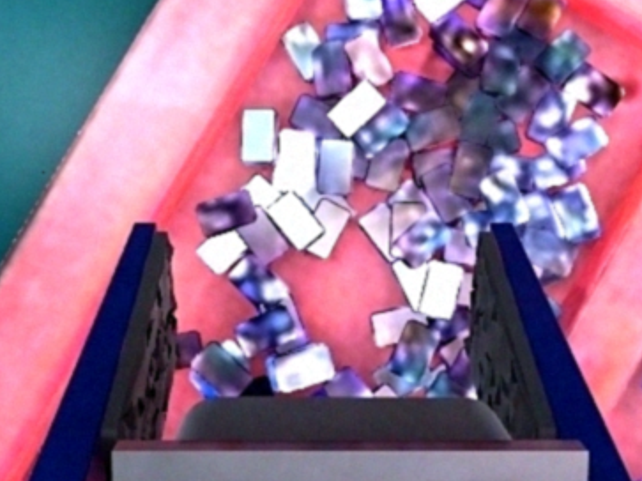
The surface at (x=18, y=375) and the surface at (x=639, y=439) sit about 14.7 centimetres from each other.
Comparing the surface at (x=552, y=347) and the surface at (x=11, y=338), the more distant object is the surface at (x=11, y=338).
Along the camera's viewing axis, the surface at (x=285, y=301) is 23.4 centimetres out.
